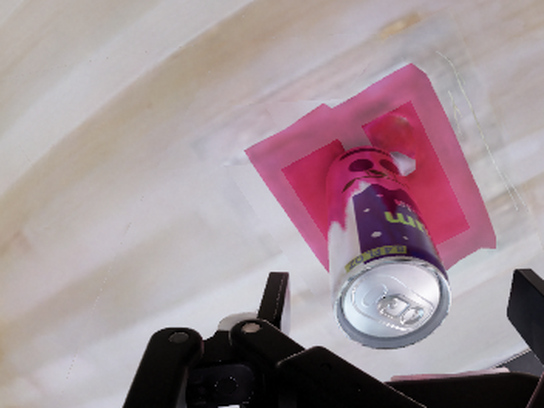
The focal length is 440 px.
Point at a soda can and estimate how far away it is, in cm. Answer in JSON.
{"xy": [384, 283], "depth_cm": 17.8}
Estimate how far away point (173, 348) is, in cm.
9.9
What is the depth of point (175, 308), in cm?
35.5
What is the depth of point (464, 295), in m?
0.355
